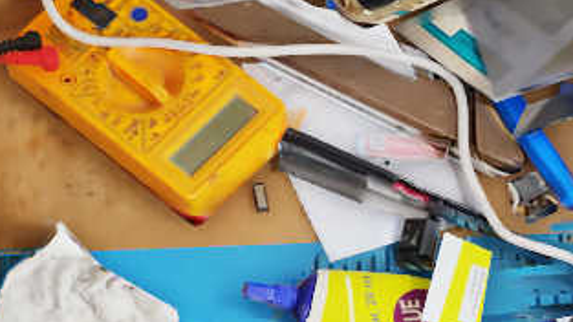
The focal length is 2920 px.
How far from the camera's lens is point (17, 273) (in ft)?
4.385

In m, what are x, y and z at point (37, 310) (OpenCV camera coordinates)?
(-0.113, 0.068, 1.325)

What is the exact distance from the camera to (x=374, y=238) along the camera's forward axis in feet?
4.411

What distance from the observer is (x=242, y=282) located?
4.390ft

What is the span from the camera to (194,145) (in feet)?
4.424

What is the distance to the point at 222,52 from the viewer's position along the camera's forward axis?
135.9cm

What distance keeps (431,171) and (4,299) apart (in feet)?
0.678

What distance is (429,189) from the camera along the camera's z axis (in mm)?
1356

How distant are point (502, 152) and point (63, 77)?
208 mm

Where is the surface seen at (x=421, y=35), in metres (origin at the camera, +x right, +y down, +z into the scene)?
(0.064, -0.059, 1.388)

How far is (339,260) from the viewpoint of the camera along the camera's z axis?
1341mm

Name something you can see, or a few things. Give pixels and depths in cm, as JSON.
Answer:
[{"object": "translucent sleeve", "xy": [544, 32], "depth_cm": 136.0}]

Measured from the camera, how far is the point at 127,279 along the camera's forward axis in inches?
52.85

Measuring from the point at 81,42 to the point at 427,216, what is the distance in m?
0.185
